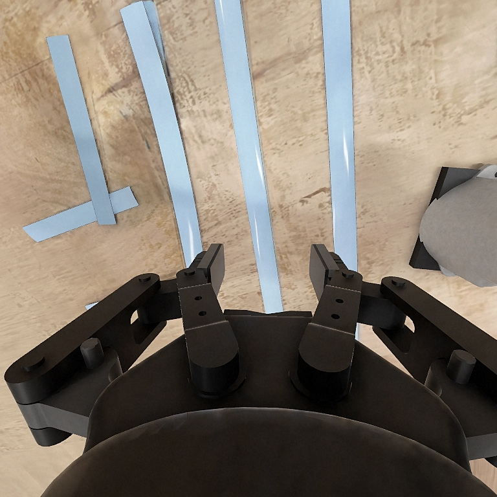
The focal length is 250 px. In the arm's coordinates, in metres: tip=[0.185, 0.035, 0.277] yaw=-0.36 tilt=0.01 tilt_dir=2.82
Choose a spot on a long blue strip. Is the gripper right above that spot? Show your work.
Long blue strip: at (345, 142)
Spot straight below the gripper: (267, 187)
Gap right in the image ≈ 0.120 m
Gap up in the image ≈ 0.068 m
Image right, in the arm's axes = (cos(yaw), sin(yaw)) = (cos(-0.36), sin(-0.36)) = (0.936, -0.352)
Image up, in the arm's axes = (-sin(yaw), cos(yaw)) = (0.352, 0.936)
Move = gap right × image right + gap up × image up = 0.120 × (0.936, -0.352) + 0.068 × (0.352, 0.936) = (0.136, 0.021) m
New position = tip + move = (0.185, 0.035) + (0.136, 0.021) = (0.321, 0.056) m
Length of the move = √(0.136² + 0.021²) = 0.138 m
Lined up (within 0.02 m)? 0.138 ≥ 0.02, so no
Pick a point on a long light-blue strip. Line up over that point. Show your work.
Long light-blue strip: at (155, 72)
Spot straight below the gripper: (267, 187)
Gap right in the image ≈ -0.164 m
Gap up in the image ≈ 0.168 m
Image right, in the arm's axes = (cos(yaw), sin(yaw)) = (cos(-0.36), sin(-0.36)) = (0.936, -0.352)
Image up, in the arm's axes = (-sin(yaw), cos(yaw)) = (0.352, 0.936)
Move = gap right × image right + gap up × image up = -0.164 × (0.936, -0.352) + 0.168 × (0.352, 0.936) = (-0.094, 0.215) m
New position = tip + move = (0.185, 0.035) + (-0.094, 0.215) = (0.091, 0.250) m
Length of the move = √((-0.094)² + 0.215²) = 0.235 m
Already lined up (within 0.02 m)? 0.235 ≥ 0.02, so no
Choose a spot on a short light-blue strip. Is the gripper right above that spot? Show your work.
Short light-blue strip: at (76, 112)
Spot straight below the gripper: (267, 187)
Gap right in the image ≈ -0.307 m
Gap up in the image ≈ 0.121 m
Image right, in the arm's axes = (cos(yaw), sin(yaw)) = (cos(-0.36), sin(-0.36)) = (0.936, -0.352)
Image up, in the arm's axes = (-sin(yaw), cos(yaw)) = (0.352, 0.936)
Move = gap right × image right + gap up × image up = -0.307 × (0.936, -0.352) + 0.121 × (0.352, 0.936) = (-0.245, 0.221) m
New position = tip + move = (0.185, 0.035) + (-0.245, 0.221) = (-0.060, 0.256) m
Length of the move = √((-0.245)² + 0.221²) = 0.330 m
Lined up (within 0.02 m)? 0.330 ≥ 0.02, so no
